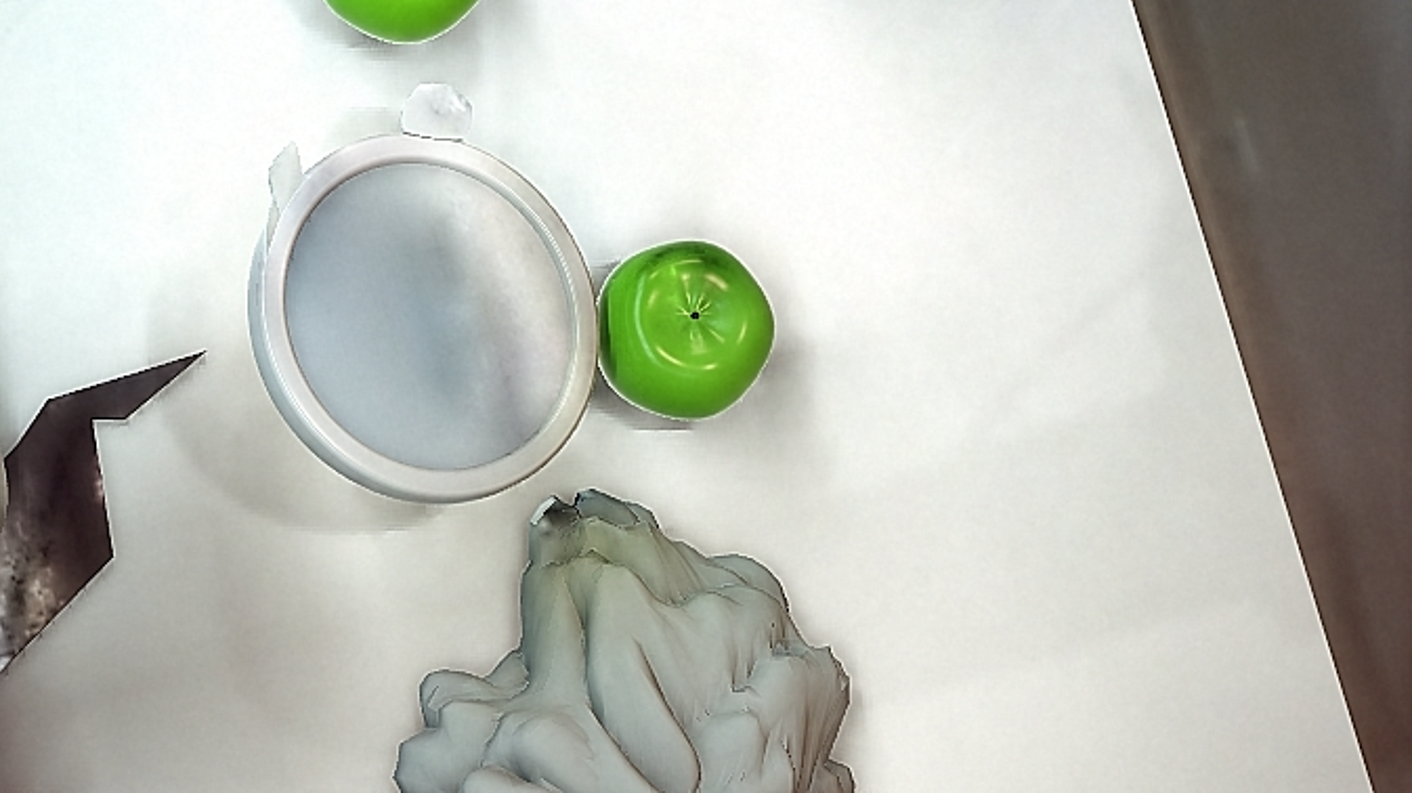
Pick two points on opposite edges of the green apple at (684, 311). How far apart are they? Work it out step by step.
Physical span: about 7.9 cm
Edges: (682, 241), (688, 419)
Span in the image = sqrt((688 - 682)^2 + (419 - 241)^2) = 178 px
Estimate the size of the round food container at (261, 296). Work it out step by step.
Physical span: about 16.1 cm
Edges: (293, 189), (556, 452)
Span in the image = sqrt((556 - 293)^2 + (452 - 189)^2) = 372 px
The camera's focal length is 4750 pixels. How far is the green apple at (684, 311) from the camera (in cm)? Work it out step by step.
Distance = focal length * physical span / span in the image = 4750 * 7.9 / 178 = 210.8 cm
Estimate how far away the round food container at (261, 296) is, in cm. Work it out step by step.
Distance = focal length * physical span / span in the image = 4750 * 16.1 / 372 = 205.6 cm
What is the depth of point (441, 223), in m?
2.07
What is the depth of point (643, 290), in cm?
209.9
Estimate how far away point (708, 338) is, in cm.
210.0
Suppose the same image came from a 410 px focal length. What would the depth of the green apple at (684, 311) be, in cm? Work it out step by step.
Distance = focal length * physical span / span in the image = 410 * 7.9 / 178 = 18.2 cm
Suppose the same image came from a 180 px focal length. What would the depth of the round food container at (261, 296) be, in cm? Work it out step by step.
Distance = focal length * physical span / span in the image = 180 * 16.1 / 372 = 7.8 cm
